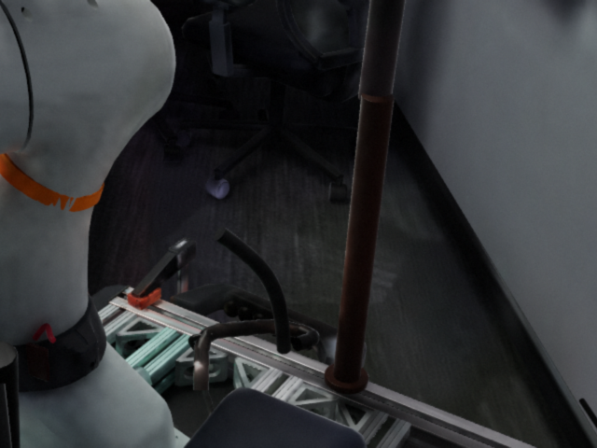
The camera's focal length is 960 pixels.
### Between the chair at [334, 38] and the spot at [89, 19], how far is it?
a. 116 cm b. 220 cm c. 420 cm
b

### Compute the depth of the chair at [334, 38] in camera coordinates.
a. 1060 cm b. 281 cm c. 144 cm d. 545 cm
b

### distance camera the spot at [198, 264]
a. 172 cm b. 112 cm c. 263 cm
c

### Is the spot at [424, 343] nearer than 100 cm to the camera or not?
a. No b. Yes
a

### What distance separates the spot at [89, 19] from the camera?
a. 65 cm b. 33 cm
a

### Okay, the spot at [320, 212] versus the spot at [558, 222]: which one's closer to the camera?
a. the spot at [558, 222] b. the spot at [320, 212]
a

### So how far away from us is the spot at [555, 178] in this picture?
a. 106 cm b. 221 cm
b

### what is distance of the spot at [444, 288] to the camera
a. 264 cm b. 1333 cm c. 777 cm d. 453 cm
a

